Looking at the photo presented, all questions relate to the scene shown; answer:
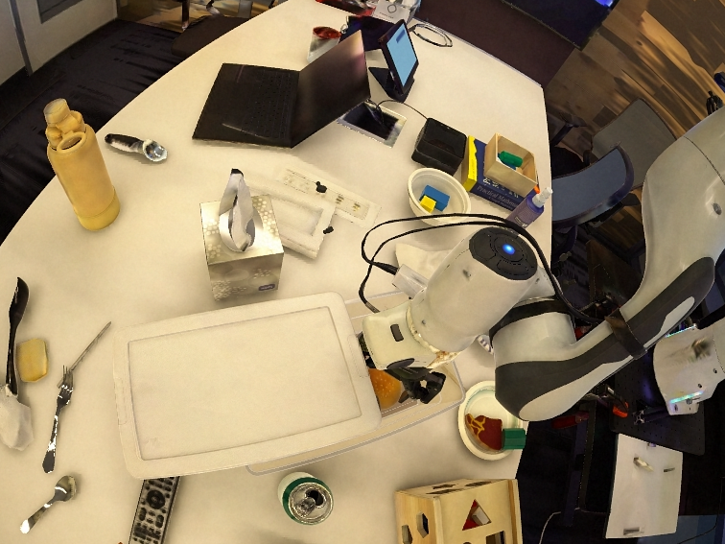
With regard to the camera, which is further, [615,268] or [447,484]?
[615,268]

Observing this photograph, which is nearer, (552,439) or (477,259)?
(477,259)

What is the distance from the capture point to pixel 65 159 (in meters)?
0.40

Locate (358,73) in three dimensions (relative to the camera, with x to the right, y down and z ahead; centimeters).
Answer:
(-0.9, -44.3, 72.4)

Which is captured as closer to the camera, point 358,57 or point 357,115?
point 358,57

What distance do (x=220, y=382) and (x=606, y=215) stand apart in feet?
5.99

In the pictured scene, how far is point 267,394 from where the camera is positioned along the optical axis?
0.42m

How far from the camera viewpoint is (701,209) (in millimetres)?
204

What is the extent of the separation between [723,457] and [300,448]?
1169 mm

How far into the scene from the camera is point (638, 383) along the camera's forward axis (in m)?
0.56

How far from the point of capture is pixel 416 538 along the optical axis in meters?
0.41

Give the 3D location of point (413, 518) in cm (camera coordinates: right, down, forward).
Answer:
(7.4, 35.3, 43.1)

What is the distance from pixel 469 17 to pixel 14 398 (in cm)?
201.0

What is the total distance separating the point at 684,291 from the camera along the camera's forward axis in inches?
8.41

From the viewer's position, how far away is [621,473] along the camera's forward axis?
46.0 centimetres

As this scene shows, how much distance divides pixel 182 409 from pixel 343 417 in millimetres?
201

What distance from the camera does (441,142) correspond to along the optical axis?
84.0 centimetres
